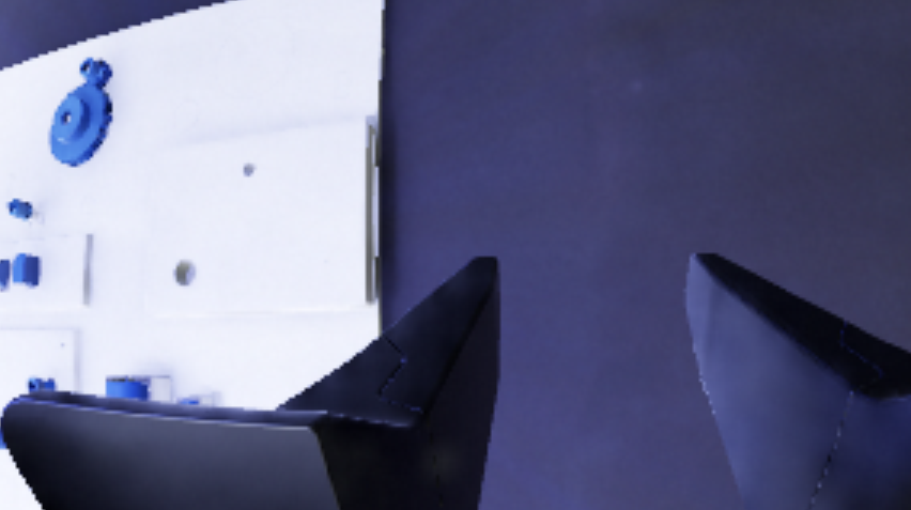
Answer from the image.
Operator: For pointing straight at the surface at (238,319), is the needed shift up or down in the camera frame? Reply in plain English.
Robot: Going by the hand-eye camera, the hand must shift toward the surface at (238,319) down.
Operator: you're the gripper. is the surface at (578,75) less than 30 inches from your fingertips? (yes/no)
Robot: Yes.
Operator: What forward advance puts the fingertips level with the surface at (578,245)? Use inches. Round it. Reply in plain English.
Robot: In the pointing direction, the distance still to close between the jaws and the surface at (578,245) is 8 inches.
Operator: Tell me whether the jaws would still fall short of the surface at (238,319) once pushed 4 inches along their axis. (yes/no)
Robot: Yes.
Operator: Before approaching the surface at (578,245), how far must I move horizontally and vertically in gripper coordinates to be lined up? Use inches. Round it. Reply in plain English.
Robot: The alignment correction needed for the surface at (578,245) in the gripper's frame is 1 inch right and 4 inches down.
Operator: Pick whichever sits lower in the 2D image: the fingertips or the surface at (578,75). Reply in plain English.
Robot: In the 2D image, the fingertips appear lower than the surface at (578,75).
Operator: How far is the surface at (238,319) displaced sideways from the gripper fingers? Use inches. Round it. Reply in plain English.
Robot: Centering the tool tip on the surface at (238,319) calls for a sideways translation of 7 inches left.
